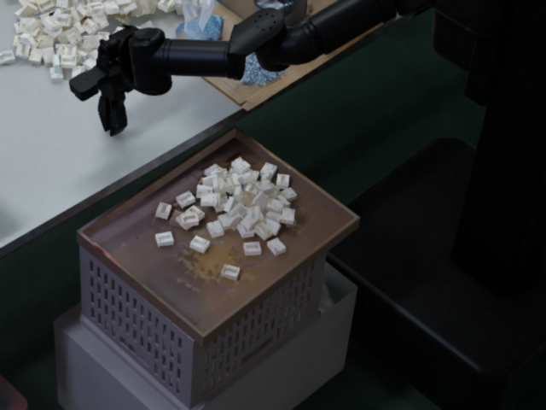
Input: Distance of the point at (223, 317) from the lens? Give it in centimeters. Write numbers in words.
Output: Three hundred twenty-three centimetres
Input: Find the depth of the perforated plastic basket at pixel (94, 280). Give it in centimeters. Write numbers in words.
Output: Three hundred thirty-nine centimetres
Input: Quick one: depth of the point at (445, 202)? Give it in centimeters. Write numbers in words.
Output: Three hundred ninety-one centimetres
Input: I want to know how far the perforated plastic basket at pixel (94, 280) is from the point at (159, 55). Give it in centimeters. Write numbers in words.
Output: Fifty-seven centimetres
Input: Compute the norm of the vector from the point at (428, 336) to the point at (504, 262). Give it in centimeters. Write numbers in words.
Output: Twenty-five centimetres
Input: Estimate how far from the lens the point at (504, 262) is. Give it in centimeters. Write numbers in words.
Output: Three hundred sixty-three centimetres
